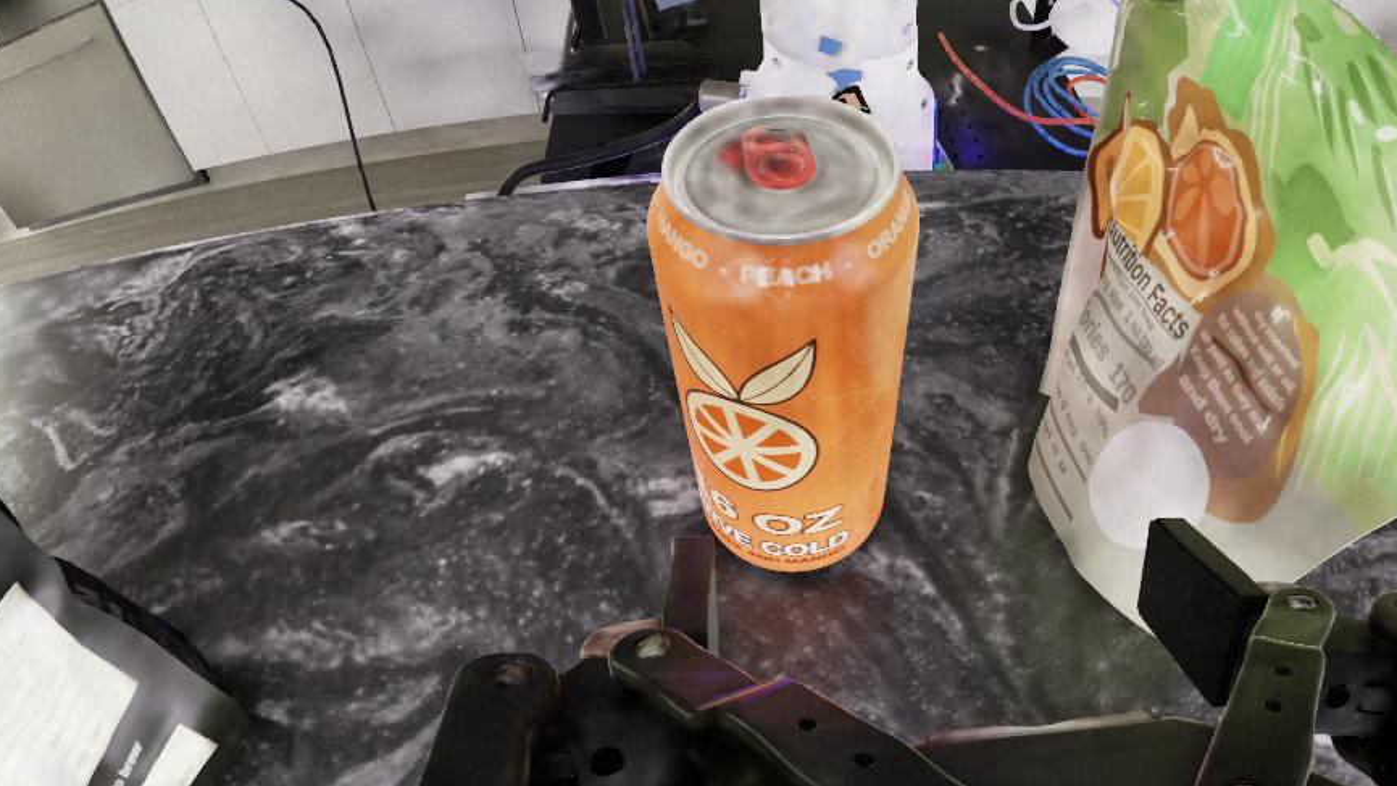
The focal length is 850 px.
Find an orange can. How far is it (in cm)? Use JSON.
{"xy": [788, 476], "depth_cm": 23.7}
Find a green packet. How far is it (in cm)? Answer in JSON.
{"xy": [1231, 383], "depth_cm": 20.7}
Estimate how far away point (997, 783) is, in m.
0.087
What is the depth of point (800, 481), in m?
0.239
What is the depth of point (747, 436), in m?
0.223
